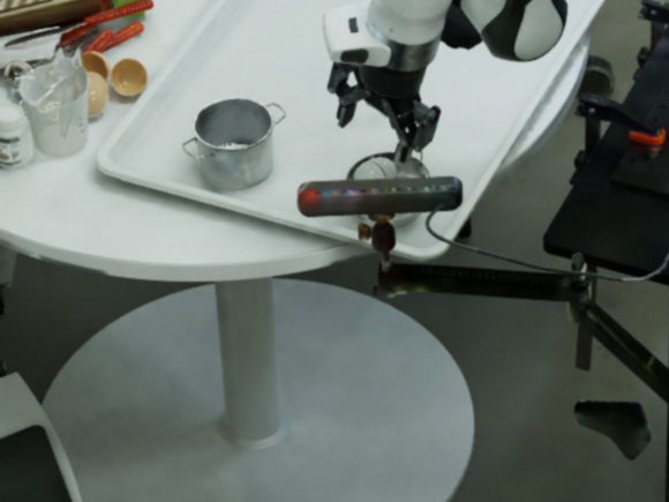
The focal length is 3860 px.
The breadth of the steel pot at (238, 142) is about 10 centimeters.
The steel pot at (238, 142) is at a depth of 463 centimeters.
